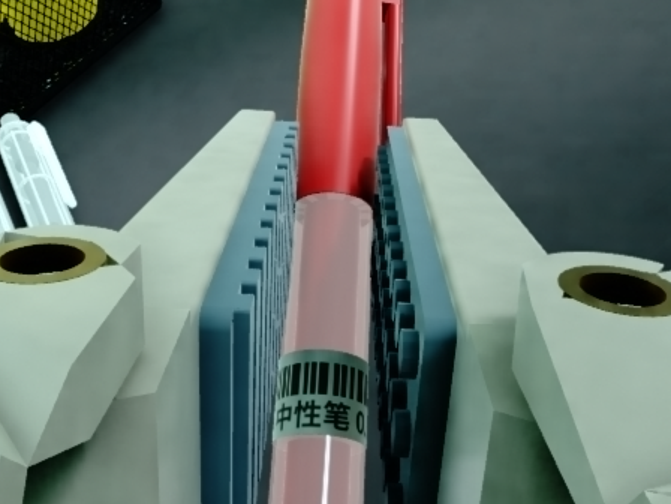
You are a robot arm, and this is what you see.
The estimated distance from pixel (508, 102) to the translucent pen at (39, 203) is 5.3 inches.
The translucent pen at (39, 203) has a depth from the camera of 8.5 inches.
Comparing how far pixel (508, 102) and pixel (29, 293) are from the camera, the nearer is pixel (29, 293).
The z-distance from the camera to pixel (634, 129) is 9.0 inches.
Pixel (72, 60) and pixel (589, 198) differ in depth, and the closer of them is pixel (589, 198).
